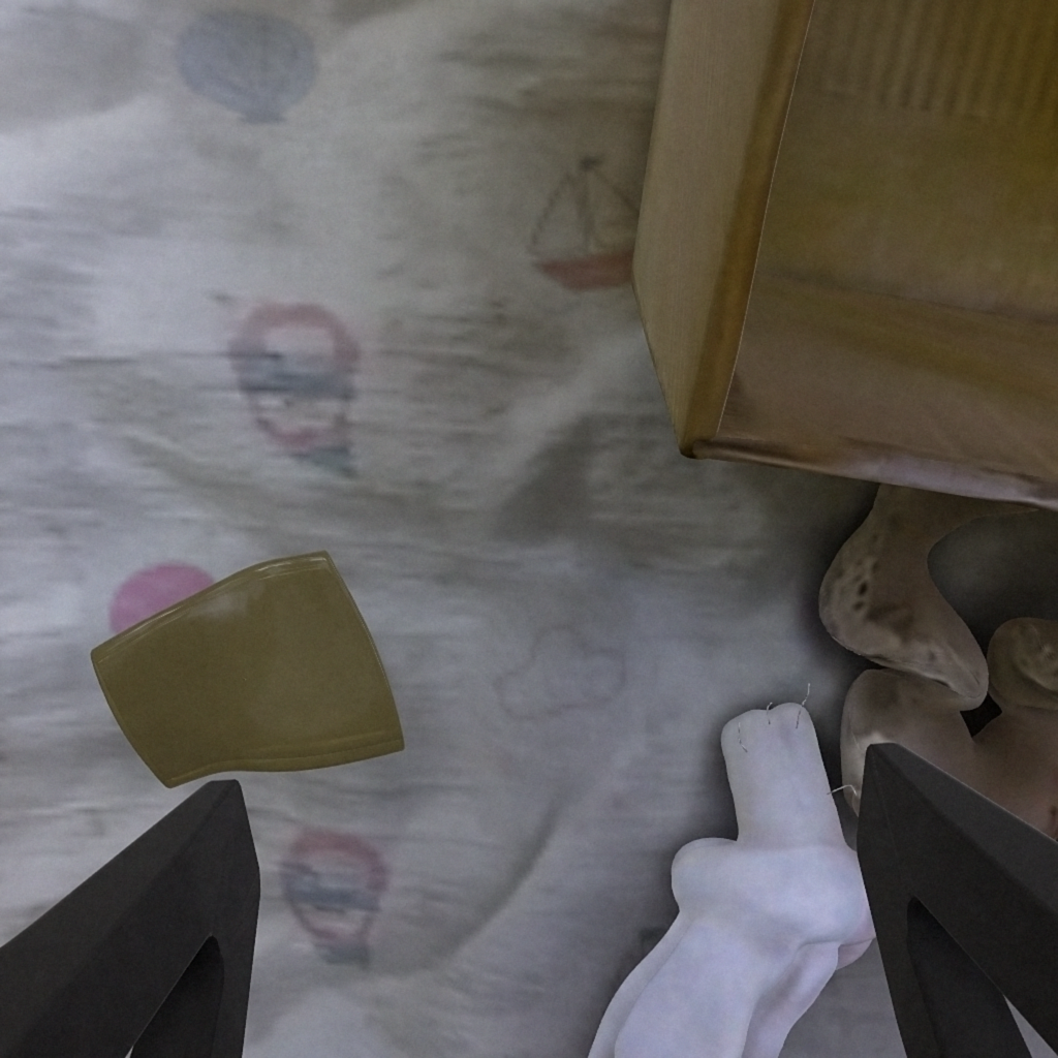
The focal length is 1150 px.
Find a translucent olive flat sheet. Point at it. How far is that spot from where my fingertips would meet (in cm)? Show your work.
Where the fingertips would meet: at (555, 810), depth ≈ 11.4 cm
Translucent olive flat sheet: at (302, 686), depth ≈ 19.8 cm
Forward = object depth - fingertip depth = 19.8 - 11.4 = 8.4 cm
Right of the fingertips ≈ -4.2 cm
Down from the fingertips ≈ -0.1 cm
Total distance = sqrt(forward^2 + right^2 + down^2) = sqrt(8.4^2 + (-4.2)^2 + (-0.1)^2) = 9.4 cm
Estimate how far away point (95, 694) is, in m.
0.21
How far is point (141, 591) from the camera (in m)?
0.21
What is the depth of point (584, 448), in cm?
19.8
